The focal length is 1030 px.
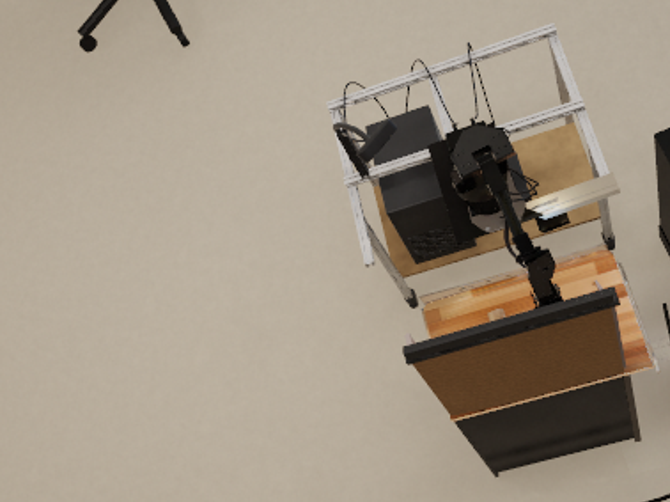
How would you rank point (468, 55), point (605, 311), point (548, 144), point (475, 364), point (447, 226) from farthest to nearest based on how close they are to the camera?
point (548, 144)
point (447, 226)
point (468, 55)
point (475, 364)
point (605, 311)

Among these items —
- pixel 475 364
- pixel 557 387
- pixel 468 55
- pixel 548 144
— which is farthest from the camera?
pixel 548 144

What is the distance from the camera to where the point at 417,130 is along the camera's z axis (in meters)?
2.428

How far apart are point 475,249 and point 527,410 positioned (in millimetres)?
592

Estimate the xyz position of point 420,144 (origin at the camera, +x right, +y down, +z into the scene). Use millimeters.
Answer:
(200, -247, 2410)

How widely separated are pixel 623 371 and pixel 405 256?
77.8 centimetres

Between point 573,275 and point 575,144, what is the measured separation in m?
0.628

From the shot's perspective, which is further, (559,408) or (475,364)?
(559,408)

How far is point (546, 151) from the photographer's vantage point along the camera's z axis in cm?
264.5

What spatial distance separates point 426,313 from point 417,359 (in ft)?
1.419

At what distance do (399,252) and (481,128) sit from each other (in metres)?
0.882

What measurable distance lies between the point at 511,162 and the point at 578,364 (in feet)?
2.725

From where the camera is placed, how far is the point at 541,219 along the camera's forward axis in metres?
2.170

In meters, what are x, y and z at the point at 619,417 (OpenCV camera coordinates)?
(0.610, 0.357, 2.260)

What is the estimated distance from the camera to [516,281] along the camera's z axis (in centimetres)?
213.4

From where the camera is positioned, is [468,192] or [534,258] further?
[468,192]

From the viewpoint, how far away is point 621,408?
7.231 feet

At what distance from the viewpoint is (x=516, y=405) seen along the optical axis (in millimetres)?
2056

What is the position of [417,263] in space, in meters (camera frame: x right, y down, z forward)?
(0.207, 0.031, 2.614)

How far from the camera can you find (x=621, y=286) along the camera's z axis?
2065mm

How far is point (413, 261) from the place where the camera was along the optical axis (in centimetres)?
263.0

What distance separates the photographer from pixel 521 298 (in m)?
2.115

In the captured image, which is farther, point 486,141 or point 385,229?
point 385,229
